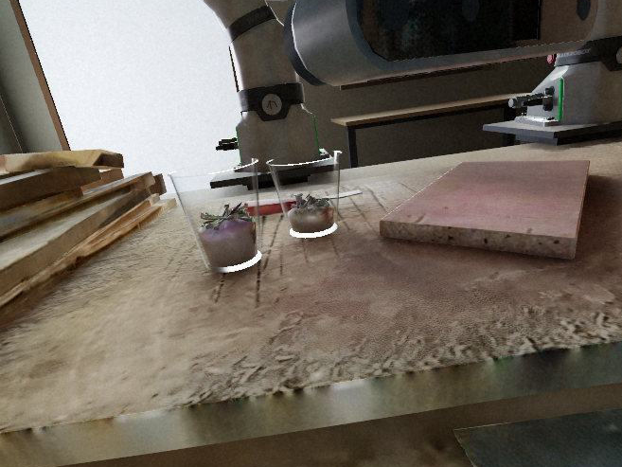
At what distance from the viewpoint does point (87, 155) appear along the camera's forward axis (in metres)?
0.431

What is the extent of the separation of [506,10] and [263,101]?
21.16 inches

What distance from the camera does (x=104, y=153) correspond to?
441 millimetres

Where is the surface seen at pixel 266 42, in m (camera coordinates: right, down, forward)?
(-0.072, -0.305, 0.583)

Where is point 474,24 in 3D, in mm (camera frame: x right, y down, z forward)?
(45, -58, 103)

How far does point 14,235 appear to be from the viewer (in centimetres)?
32.1

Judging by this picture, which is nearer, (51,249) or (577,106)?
(51,249)

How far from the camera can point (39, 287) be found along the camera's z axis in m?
0.283

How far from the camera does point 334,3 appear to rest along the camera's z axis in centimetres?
8.2

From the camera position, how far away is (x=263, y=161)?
0.640 metres

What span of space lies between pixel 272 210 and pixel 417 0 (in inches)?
13.43

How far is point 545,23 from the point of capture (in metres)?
0.122

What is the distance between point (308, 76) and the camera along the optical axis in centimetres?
10.9

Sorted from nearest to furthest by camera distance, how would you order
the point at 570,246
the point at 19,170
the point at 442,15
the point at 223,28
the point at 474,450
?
the point at 442,15 → the point at 474,450 → the point at 570,246 → the point at 19,170 → the point at 223,28

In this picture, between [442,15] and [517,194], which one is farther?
[517,194]

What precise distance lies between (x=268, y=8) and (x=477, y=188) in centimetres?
43.2

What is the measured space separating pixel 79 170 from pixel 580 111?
2.714ft
